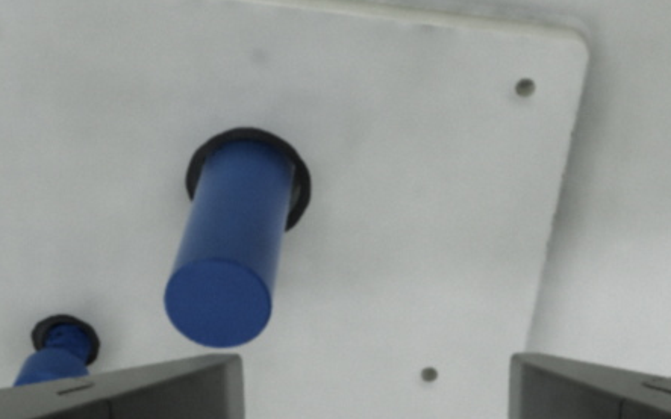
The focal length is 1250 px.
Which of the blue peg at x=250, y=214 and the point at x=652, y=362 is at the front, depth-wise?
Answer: The blue peg at x=250, y=214.
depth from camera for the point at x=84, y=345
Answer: 23.6 centimetres.
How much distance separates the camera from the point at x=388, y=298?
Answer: 23.2 centimetres.
